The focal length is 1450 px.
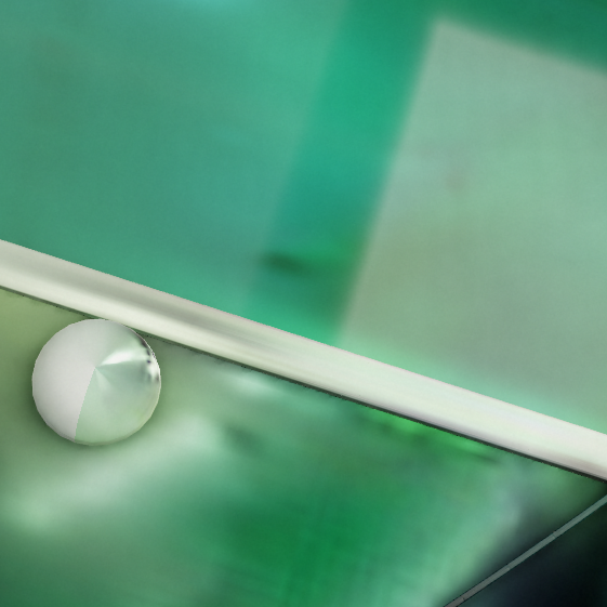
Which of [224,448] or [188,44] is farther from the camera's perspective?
[188,44]

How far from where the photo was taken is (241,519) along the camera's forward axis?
1.09 m

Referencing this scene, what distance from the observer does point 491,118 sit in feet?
4.02

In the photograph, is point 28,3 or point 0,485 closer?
point 0,485

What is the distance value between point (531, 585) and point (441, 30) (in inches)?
18.77

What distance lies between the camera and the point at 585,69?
1250 millimetres

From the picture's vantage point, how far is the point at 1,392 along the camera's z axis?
1106 millimetres

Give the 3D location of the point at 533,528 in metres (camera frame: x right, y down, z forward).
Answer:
(0.178, 0.174, 1.115)

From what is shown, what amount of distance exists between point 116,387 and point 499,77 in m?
0.43

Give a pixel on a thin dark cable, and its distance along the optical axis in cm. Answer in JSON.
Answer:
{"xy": [522, 556], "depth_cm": 109.9}

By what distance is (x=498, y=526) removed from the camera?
111.3 cm

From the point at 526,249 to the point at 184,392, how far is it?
30.6cm

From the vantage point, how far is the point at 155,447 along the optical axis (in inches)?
43.48

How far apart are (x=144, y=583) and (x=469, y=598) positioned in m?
0.24

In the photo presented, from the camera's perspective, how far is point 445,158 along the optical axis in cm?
120.9

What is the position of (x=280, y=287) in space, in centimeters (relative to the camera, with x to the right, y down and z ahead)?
(-1.8, -1.3, 115.7)

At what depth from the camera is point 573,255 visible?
1192 mm
